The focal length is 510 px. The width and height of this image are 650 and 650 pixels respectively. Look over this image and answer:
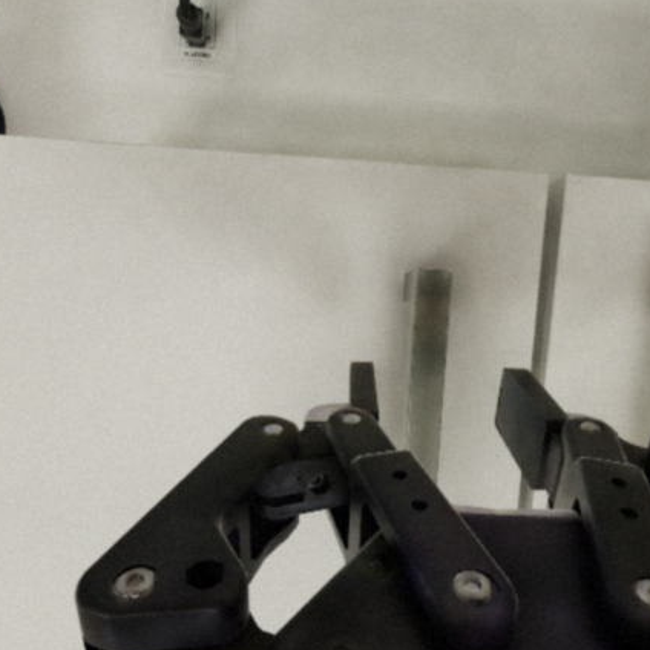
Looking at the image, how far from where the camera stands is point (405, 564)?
7.6cm

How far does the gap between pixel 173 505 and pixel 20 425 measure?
0.513 feet

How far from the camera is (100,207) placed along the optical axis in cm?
20.6

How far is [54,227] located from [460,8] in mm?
479

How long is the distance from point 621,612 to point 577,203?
0.176m

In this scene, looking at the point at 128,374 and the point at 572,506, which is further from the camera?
the point at 128,374

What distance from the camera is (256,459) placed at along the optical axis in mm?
104

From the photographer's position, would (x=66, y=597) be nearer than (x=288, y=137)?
Yes

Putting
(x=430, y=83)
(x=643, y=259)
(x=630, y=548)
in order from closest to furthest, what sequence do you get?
1. (x=630, y=548)
2. (x=643, y=259)
3. (x=430, y=83)

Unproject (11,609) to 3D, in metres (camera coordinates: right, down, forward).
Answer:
(-0.132, 0.121, 0.216)

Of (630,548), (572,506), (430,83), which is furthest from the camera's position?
(430,83)

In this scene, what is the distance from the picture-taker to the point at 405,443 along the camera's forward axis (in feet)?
0.583

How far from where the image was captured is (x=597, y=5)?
512 millimetres

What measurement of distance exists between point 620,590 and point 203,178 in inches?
7.46

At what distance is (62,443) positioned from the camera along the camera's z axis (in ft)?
0.694

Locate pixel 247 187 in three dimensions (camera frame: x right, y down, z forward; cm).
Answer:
(-3.0, -5.4, 20.5)

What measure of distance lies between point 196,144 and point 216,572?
0.510 m

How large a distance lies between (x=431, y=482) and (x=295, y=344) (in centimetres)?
12.4

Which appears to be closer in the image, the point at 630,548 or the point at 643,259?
the point at 630,548

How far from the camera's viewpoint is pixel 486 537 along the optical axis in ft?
0.283

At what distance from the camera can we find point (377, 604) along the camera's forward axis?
2.85 inches

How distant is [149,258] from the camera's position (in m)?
0.207

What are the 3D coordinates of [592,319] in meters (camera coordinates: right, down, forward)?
(0.111, -0.002, 0.206)
